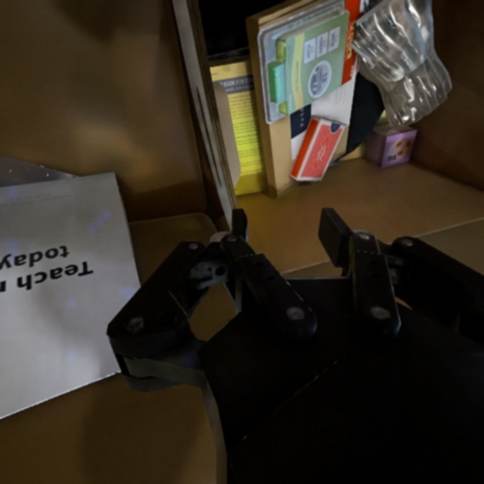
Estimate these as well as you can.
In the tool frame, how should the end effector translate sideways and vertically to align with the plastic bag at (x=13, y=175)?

Left: 34.5 centimeters, then down: 2.7 centimeters

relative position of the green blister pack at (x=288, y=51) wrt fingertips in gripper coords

Right: 2.5 centimeters, then up: 11.1 centimeters, then forward: 17.1 centimeters

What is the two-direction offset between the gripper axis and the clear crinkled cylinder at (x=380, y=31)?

Right: 15.0 centimeters, then up: 14.0 centimeters

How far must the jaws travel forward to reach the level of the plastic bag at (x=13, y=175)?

Around 21.3 centimeters

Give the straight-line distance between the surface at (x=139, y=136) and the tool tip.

Around 33.7 centimeters

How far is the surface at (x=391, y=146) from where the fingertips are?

Around 42.1 centimeters

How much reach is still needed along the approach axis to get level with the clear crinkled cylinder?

Around 24.7 centimeters

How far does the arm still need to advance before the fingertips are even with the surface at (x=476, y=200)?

Around 18.8 centimeters

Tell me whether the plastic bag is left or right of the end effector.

Left

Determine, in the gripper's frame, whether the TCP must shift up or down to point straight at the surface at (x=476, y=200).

Down

